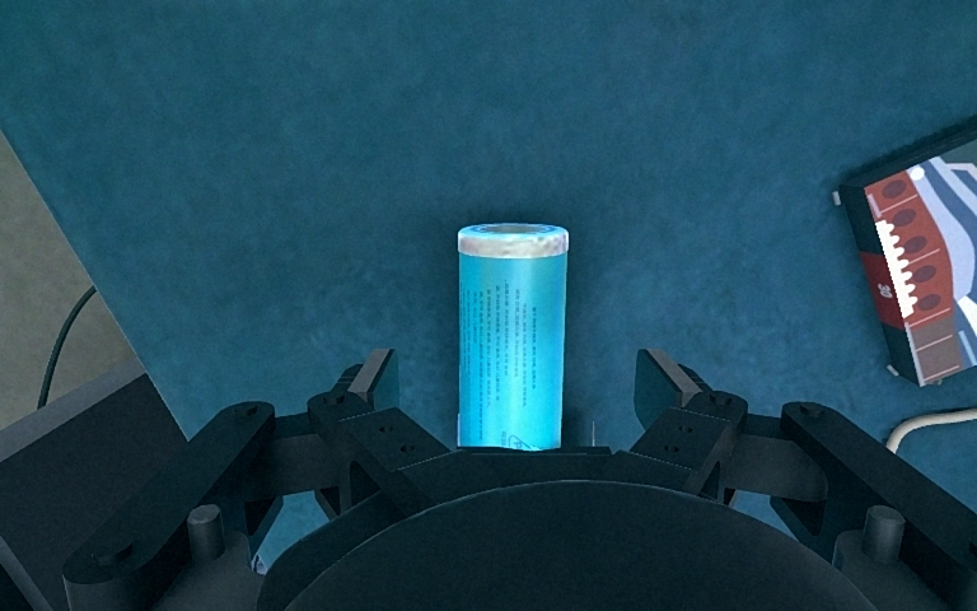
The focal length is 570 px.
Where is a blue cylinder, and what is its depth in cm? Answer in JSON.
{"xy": [504, 261], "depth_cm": 21.5}
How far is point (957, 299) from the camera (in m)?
0.24
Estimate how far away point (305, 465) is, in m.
0.13
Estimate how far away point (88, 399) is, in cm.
42.9
